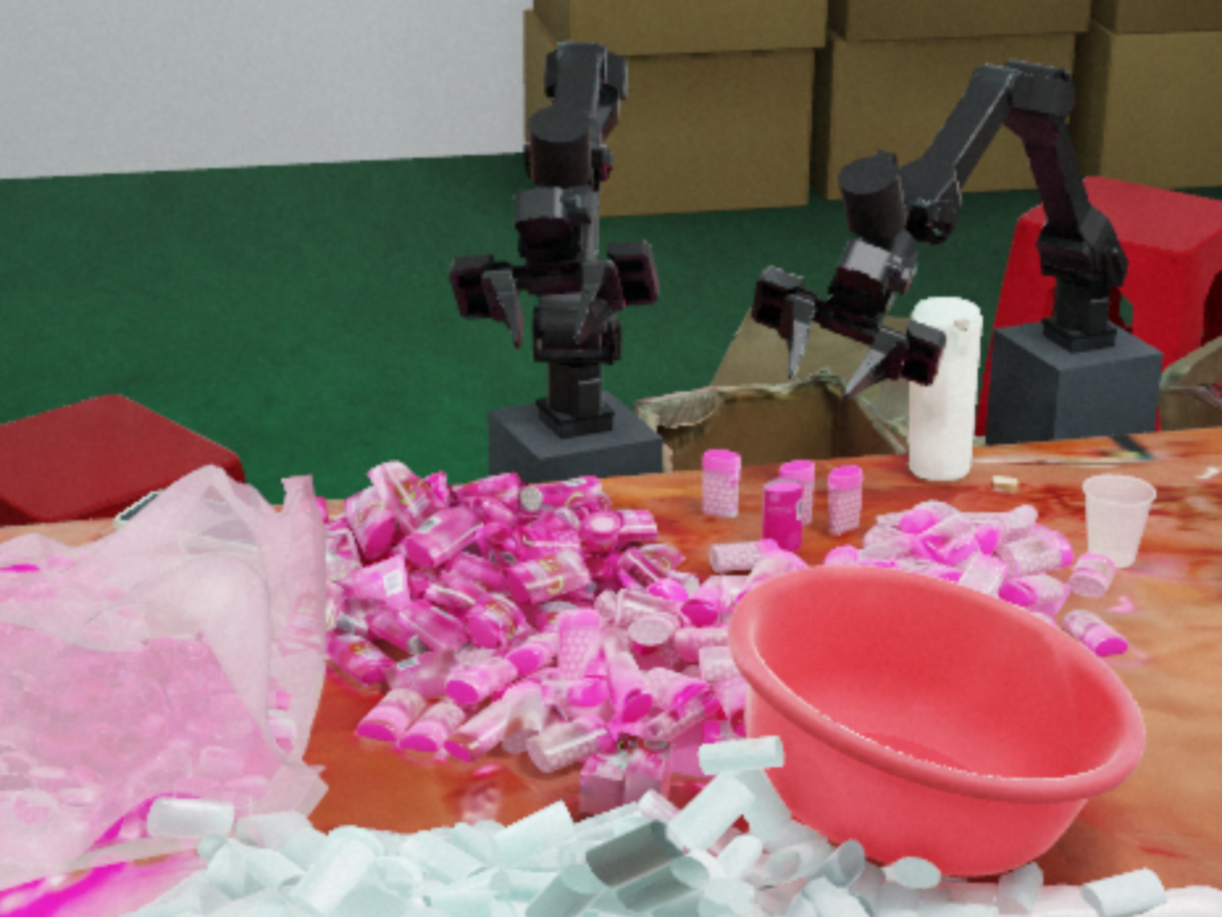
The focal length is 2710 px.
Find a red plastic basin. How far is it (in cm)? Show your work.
Pixel: (960, 776)
Edge pixels: (728, 645), (1100, 794)
Apparent span = √((1100 − 728)² + (794 − 645)²) = 401 px
Physical span ≈ 29.6 cm
Distance from the camera = focal length × physical span ÷ apparent span = 2710 × 29.6 ÷ 401 = 200.0 cm
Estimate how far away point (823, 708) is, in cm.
220.6
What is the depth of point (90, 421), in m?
3.39
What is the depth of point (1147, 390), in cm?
309.0
